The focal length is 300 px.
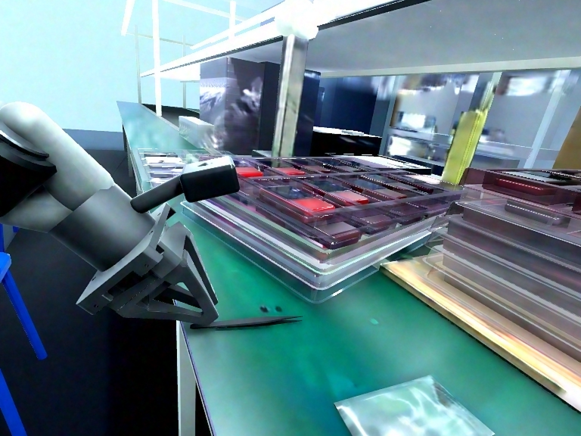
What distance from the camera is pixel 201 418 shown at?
0.950 metres

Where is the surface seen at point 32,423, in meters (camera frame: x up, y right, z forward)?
(-0.607, -0.764, 0.877)

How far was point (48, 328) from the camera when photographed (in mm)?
1218

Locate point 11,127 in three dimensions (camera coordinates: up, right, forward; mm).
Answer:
(50, -155, 165)

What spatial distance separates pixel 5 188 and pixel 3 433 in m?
1.134

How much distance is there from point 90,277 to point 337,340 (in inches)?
66.68

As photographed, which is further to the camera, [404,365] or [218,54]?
[218,54]

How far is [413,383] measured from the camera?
25.3 cm

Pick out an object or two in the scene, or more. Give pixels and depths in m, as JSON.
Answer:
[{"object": "flat board", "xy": [490, 337], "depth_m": 0.311}, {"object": "dark grey tweezers", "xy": [257, 321], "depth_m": 0.301}, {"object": "stacked tray", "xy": [460, 215], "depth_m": 0.363}]

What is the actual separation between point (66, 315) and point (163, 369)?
1.835 ft

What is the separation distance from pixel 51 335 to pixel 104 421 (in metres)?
0.499

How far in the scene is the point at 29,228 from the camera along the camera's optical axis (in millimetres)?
204

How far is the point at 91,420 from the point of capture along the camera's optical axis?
2.968ft

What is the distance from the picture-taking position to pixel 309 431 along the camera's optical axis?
210mm

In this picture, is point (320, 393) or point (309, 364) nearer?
point (320, 393)

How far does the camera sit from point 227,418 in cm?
21.2

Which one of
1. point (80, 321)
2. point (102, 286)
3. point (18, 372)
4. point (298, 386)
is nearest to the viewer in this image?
point (102, 286)

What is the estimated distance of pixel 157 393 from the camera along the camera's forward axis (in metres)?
1.011
